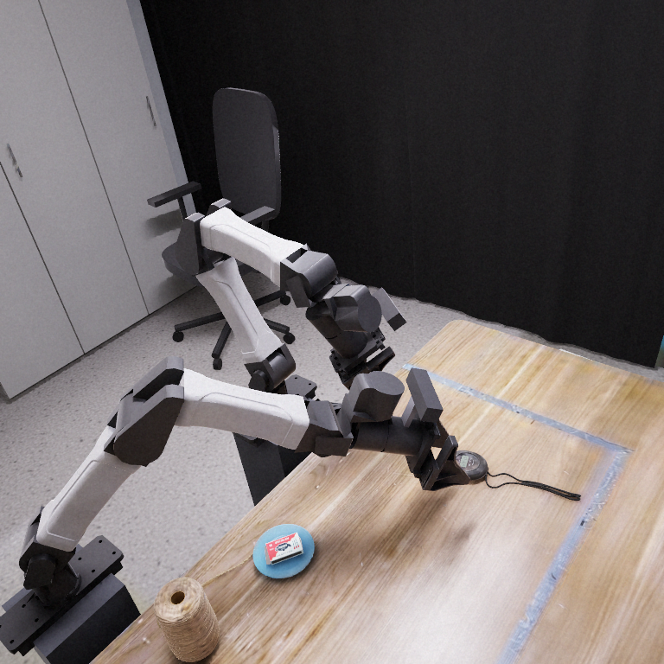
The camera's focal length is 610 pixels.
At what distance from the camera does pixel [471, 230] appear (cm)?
269.3 cm
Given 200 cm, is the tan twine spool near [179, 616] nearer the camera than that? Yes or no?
yes
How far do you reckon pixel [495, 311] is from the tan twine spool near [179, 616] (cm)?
231.3 cm
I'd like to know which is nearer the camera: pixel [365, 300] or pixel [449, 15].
pixel [365, 300]
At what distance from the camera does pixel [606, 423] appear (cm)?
112.9 cm
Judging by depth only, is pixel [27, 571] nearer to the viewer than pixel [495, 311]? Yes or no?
yes
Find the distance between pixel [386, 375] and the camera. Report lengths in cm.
89.4 cm
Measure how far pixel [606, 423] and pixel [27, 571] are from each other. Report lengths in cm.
99.2 cm
